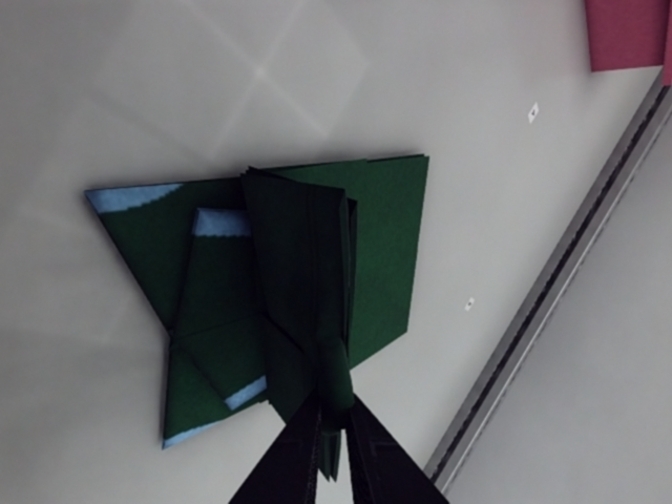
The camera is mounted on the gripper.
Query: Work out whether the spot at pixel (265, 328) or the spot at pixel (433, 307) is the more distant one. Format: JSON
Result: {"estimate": "spot at pixel (433, 307)"}
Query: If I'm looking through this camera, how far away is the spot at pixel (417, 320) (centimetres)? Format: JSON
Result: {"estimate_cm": 34.1}
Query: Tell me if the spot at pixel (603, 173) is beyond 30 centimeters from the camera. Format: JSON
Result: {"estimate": true}
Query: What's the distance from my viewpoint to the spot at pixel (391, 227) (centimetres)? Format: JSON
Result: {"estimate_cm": 23.1}
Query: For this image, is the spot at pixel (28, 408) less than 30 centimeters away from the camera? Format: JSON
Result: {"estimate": true}
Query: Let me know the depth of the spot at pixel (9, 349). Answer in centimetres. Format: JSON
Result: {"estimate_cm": 13.4}
